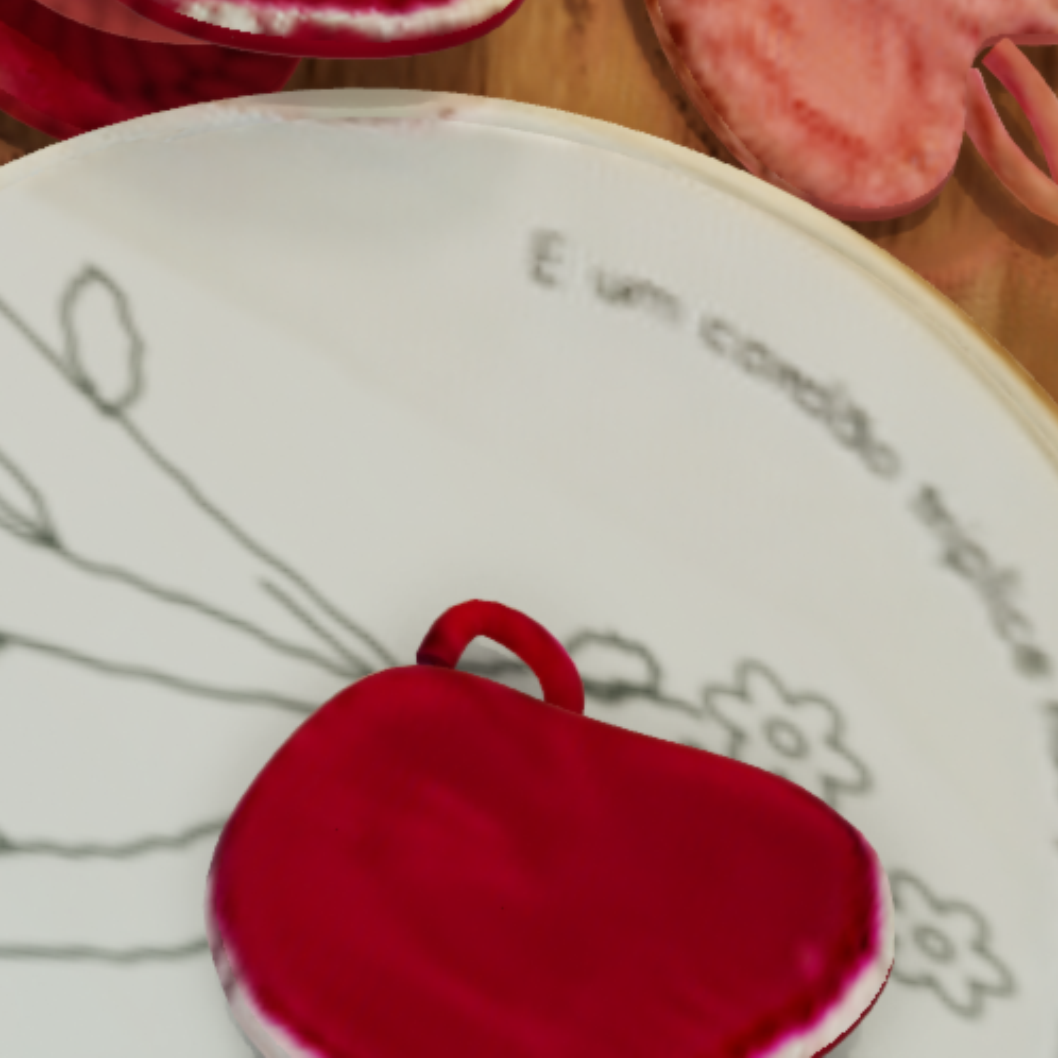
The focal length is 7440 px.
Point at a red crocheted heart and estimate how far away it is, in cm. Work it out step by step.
Position in the image: (366, 838)
Opposite edges: (223, 828), (858, 828)
Size in pixels = 858 - 223 = 635 px
Real size: about 5.8 cm
Depth = focal length * real size / size in pixels = 7440 * 5.8 / 635 = 68.0 cm
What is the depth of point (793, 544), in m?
0.706
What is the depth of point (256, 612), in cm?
68.1
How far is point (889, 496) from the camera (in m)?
0.712
